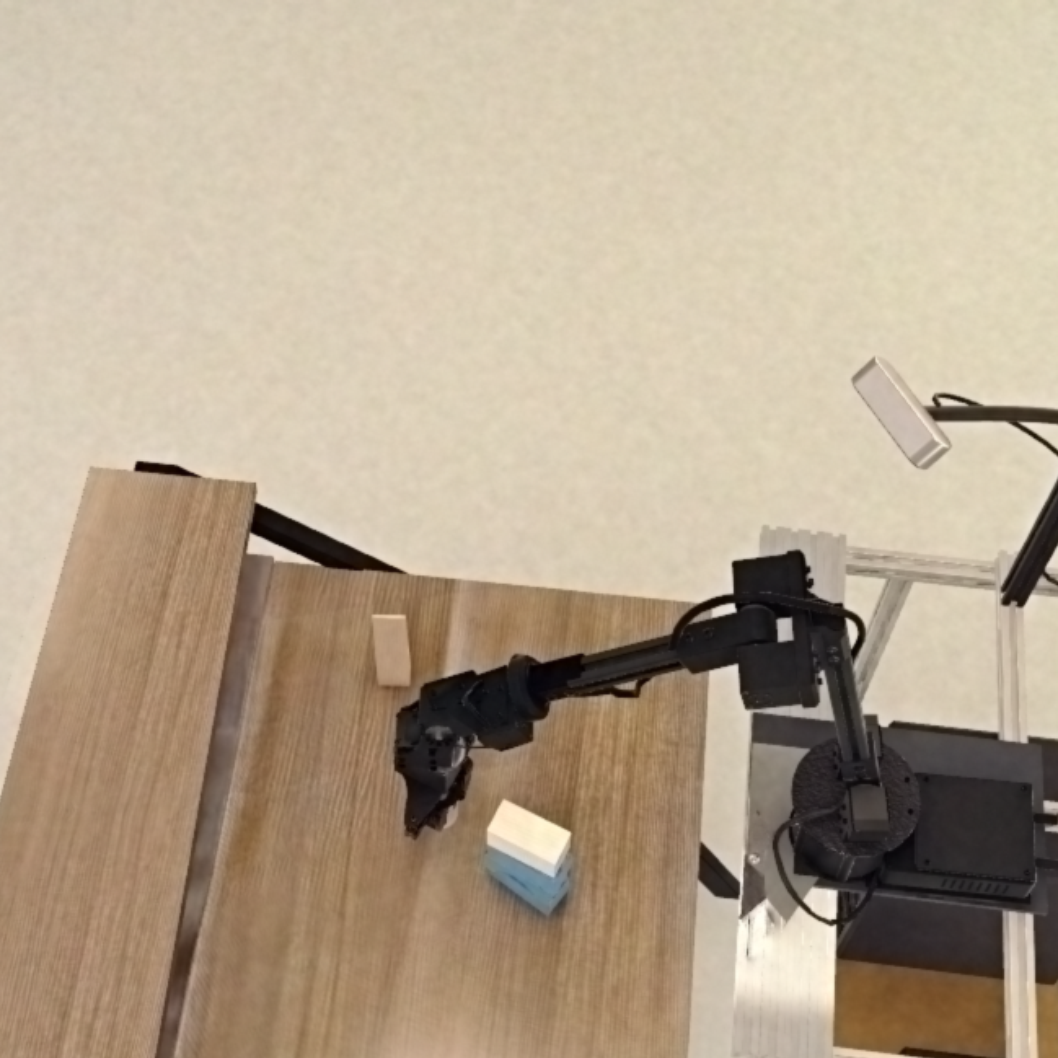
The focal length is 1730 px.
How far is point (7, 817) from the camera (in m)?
1.33
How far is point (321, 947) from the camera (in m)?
1.42
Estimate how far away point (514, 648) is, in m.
1.55
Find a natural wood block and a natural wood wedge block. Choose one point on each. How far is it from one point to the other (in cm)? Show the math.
Natural wood block: pixel (553, 846), depth ~ 133.1 cm
Natural wood wedge block: pixel (388, 657), depth ~ 150.5 cm
Difference across the image ~ 19.5 cm
Depth difference = 150.5 - 133.1 = 17.4 cm
Distance = sqrt(difference across the image**2 + depth difference**2) = sqrt(19.5**2 + 17.4**2) = 26.1 cm
